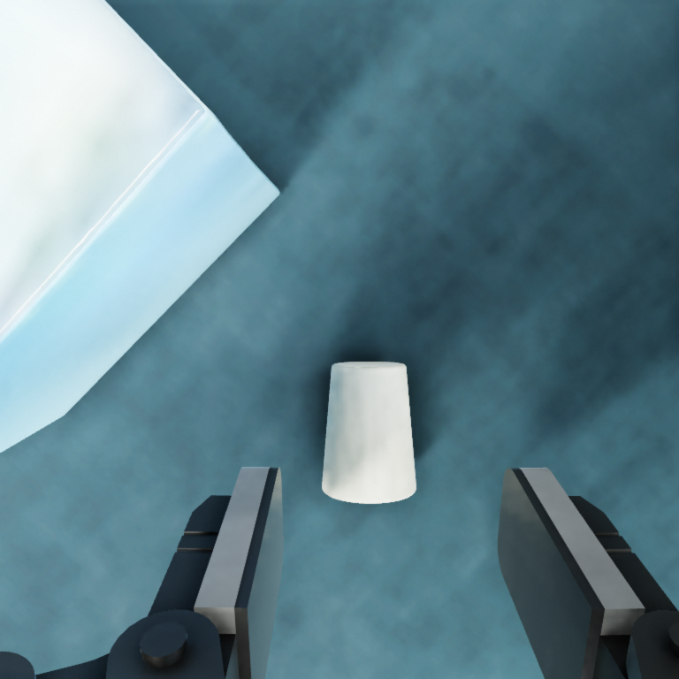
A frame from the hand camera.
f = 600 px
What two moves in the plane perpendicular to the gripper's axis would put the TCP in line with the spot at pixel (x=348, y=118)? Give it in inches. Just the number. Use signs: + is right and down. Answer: (-0.3, -2.8)
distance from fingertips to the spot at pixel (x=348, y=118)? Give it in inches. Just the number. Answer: 3.3
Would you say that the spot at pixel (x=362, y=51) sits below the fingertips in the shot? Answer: no
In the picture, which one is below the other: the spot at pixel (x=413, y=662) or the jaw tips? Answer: the spot at pixel (x=413, y=662)
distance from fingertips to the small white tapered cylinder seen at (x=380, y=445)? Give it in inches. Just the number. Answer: 0.7
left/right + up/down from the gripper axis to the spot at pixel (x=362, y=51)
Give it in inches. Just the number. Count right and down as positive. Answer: (-0.2, -3.3)
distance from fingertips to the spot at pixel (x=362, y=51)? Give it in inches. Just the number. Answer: 3.8
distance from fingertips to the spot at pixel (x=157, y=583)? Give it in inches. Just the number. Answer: 2.7
